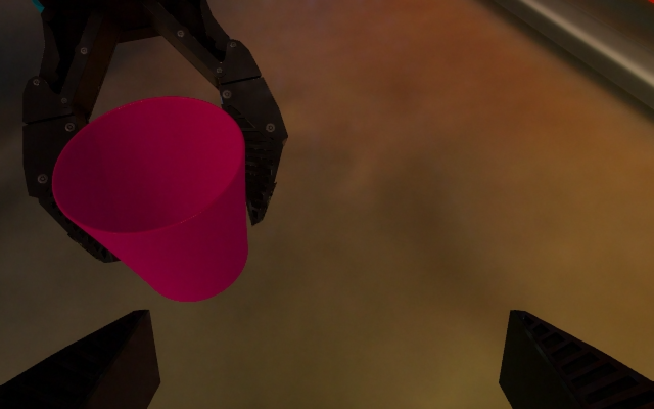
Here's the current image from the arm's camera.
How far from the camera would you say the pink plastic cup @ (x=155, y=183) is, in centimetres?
24.5cm
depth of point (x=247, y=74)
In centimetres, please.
23.4cm
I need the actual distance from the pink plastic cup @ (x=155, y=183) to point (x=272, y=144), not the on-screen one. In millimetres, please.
69mm
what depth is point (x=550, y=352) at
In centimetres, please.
11.5cm
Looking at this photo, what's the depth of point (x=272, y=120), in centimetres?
23.4cm
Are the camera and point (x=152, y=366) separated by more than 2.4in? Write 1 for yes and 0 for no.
1
